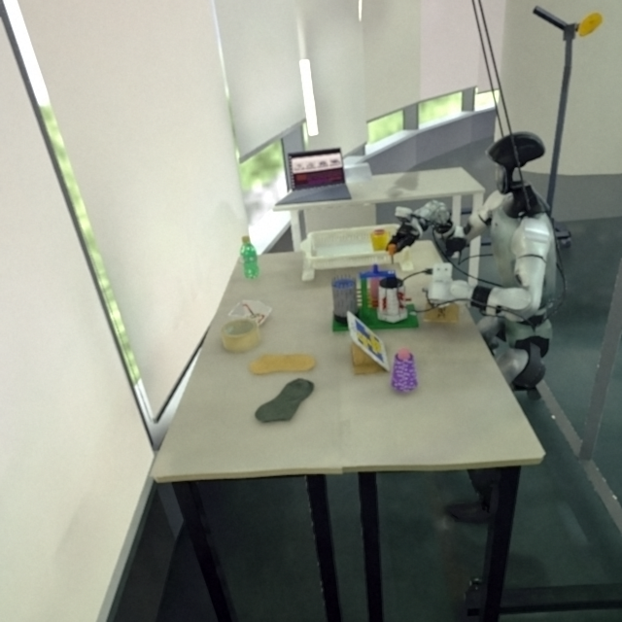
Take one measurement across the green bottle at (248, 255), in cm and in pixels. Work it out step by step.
Actual size ≈ 13.6 cm
Edges: (246, 243), (252, 278)
Apparent size = √((252 − 246)² + (278 − 243)²) = 36 px
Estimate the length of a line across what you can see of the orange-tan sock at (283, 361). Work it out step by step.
Actual size ≈ 17.7 cm
Edges: (249, 365), (314, 359)
Apparent size = √((314 − 249)² + (365 − 359)²) = 65 px
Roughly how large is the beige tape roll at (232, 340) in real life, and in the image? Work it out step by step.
Actual size ≈ 10.5 cm
Edges: (222, 338), (258, 331)
Apparent size = √((258 − 222)² + (338 − 331)²) = 37 px
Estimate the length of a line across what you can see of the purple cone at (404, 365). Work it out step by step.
Actual size ≈ 10.5 cm
Edges: (404, 347), (404, 391)
Apparent size = 391 − 347 = 44 px
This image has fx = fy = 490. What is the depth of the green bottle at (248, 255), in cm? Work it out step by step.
Depth = focal length × actual size / apparent size = 490 × 13.6 / 36 = 185.1 cm
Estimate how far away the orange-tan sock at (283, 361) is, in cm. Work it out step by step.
Depth = focal length × actual size / apparent size = 490 × 17.7 / 65 = 133.4 cm
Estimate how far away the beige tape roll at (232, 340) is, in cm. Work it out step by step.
Depth = focal length × actual size / apparent size = 490 × 10.5 / 37 = 139.1 cm
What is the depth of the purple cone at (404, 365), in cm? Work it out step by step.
Depth = focal length × actual size / apparent size = 490 × 10.5 / 44 = 116.9 cm
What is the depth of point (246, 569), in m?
1.649
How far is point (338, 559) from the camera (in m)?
1.646
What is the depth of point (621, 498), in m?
1.744
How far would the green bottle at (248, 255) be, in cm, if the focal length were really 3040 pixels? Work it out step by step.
Depth = focal length × actual size / apparent size = 3040 × 13.6 / 36 = 1148.4 cm
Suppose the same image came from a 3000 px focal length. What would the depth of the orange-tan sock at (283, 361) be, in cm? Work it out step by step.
Depth = focal length × actual size / apparent size = 3000 × 17.7 / 65 = 816.9 cm
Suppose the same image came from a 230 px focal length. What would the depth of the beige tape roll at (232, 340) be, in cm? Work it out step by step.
Depth = focal length × actual size / apparent size = 230 × 10.5 / 37 = 65.3 cm
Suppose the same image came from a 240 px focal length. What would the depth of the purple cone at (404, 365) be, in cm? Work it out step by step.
Depth = focal length × actual size / apparent size = 240 × 10.5 / 44 = 57.3 cm
